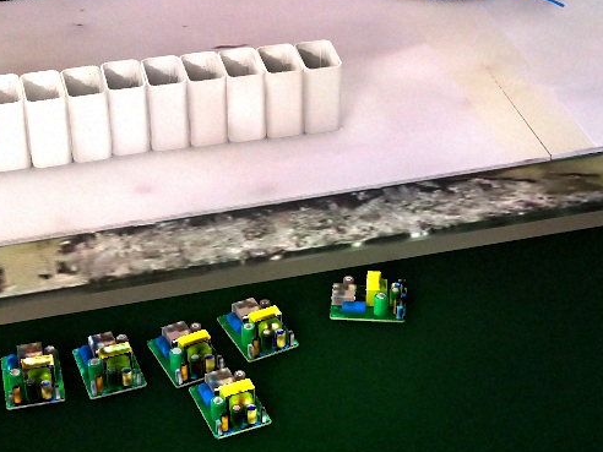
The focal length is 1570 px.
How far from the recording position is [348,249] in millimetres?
917

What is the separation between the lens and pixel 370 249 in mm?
927

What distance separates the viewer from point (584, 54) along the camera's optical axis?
109.5 cm

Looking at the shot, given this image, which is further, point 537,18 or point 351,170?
point 537,18

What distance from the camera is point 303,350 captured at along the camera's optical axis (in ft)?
2.85

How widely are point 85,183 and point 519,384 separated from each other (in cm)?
30.0

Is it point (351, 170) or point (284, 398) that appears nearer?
point (284, 398)

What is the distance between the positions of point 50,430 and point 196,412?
0.08 m

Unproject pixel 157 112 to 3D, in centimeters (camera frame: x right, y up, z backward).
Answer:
(-8.9, 7.1, -97.9)

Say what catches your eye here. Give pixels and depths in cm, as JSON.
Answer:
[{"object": "grey conveyor rail", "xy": [115, 274], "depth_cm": 89.3}, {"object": "green circuit board", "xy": [228, 409], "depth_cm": 82.2}]

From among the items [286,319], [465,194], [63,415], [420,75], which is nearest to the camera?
[63,415]

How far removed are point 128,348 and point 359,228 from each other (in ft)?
0.54

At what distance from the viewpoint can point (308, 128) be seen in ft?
3.31

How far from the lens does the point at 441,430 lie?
2.678ft

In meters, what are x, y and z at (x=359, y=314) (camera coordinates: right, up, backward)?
(0.033, -0.050, -0.890)

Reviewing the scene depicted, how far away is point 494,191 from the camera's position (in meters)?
0.96

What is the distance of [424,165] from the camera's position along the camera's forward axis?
38.65 inches

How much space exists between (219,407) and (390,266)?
0.549ft
